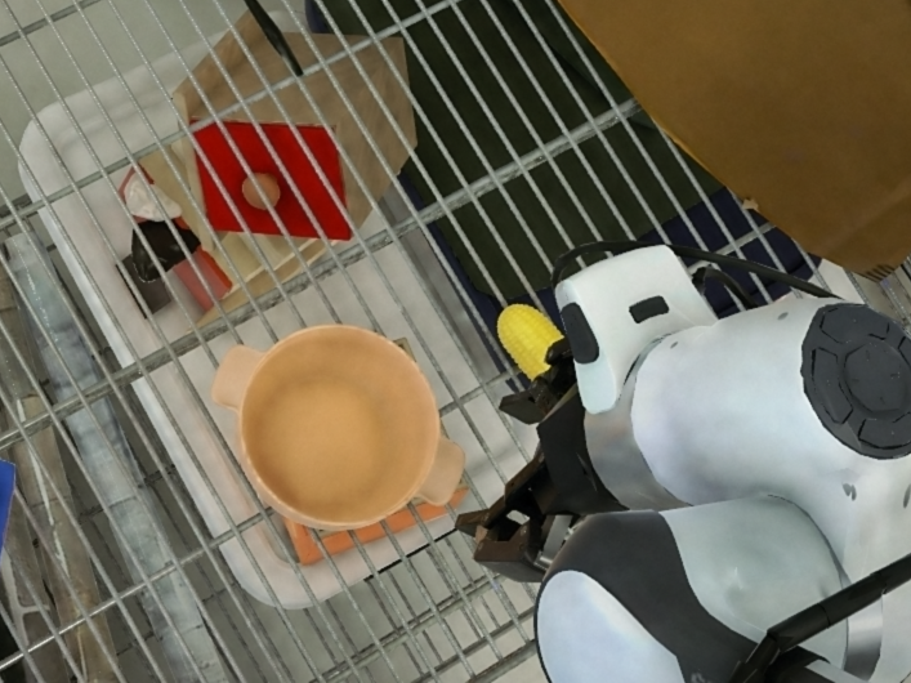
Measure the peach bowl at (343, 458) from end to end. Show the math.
Real size ~ 12.1 cm
Opposite edges: (310, 326), (365, 525)
Size in pixels = sqrt((365 - 310)**2 + (525 - 326)**2) = 206 px
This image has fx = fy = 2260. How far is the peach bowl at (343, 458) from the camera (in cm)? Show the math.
Distance from the camera = focal length * real size / size in pixels = 2260 * 12.1 / 206 = 132.7 cm
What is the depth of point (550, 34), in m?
1.860
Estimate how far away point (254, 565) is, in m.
1.328
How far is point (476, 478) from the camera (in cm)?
180.9
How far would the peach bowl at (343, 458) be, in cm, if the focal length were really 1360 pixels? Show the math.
Distance from the camera = focal length * real size / size in pixels = 1360 * 12.1 / 206 = 79.9 cm
